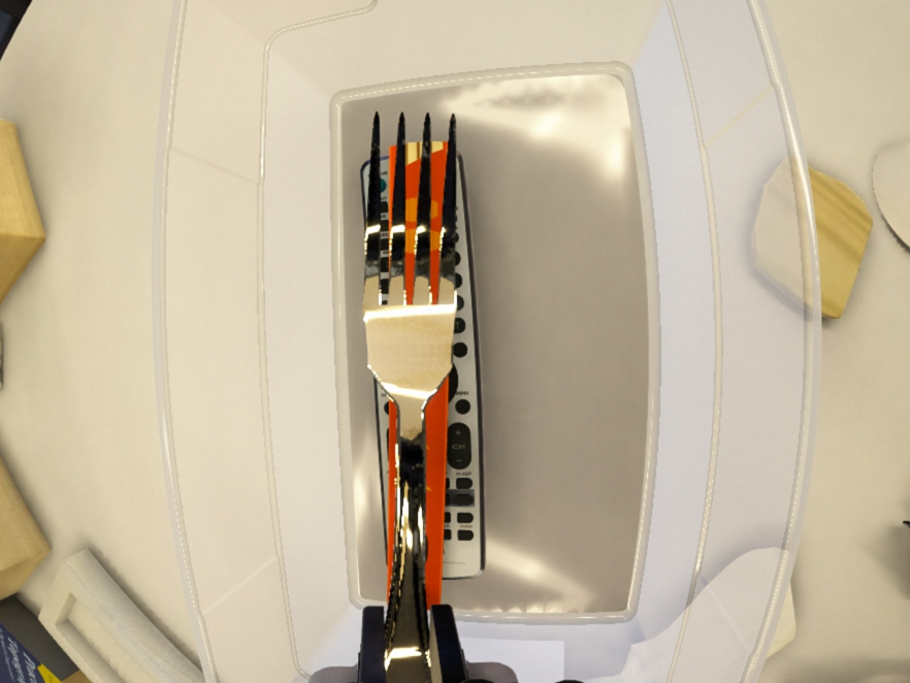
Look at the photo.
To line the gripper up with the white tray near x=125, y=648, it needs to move 7.9 in left.
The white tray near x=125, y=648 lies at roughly 11.0 in from the camera.
